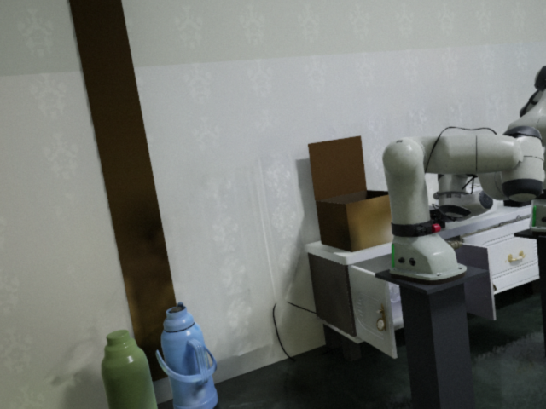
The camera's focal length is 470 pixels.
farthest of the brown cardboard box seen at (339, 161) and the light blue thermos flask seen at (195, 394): The brown cardboard box
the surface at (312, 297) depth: 2.07 m
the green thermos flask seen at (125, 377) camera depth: 1.52 m
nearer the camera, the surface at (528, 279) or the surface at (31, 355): The surface at (31, 355)
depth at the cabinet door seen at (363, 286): 1.69 m
